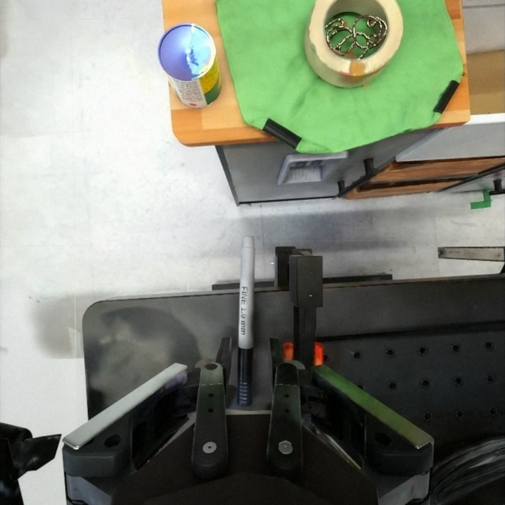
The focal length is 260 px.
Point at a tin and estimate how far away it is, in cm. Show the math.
Pixel: (176, 54)
Endpoints: (167, 77), (216, 53)
Size in pixels = √((216 - 167)² + (77 - 53)²) = 55 px
True size ≈ 6.1 cm
Depth = focal length · true size / size in pixels = 260 · 6.1 / 55 = 28.8 cm
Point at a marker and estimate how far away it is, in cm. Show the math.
Pixel: (246, 293)
Endpoints: (245, 349), (247, 235)
Size in pixels = √((247 - 245)² + (349 - 235)²) = 114 px
True size ≈ 8.8 cm
Depth = focal length · true size / size in pixels = 260 · 8.8 / 114 = 20.1 cm
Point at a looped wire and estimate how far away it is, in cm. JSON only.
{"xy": [344, 27], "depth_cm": 30.9}
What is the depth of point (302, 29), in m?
0.342
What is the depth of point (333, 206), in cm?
92.1
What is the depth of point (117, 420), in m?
0.104
